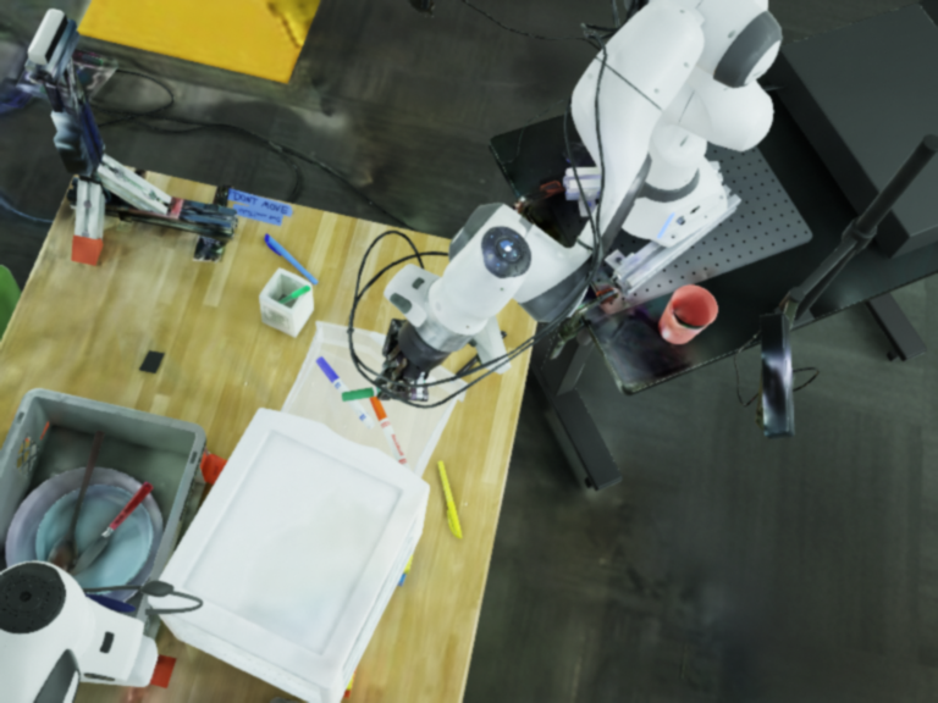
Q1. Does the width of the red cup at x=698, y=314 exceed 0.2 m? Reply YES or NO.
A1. NO

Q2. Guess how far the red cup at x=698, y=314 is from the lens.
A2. about 2.03 m

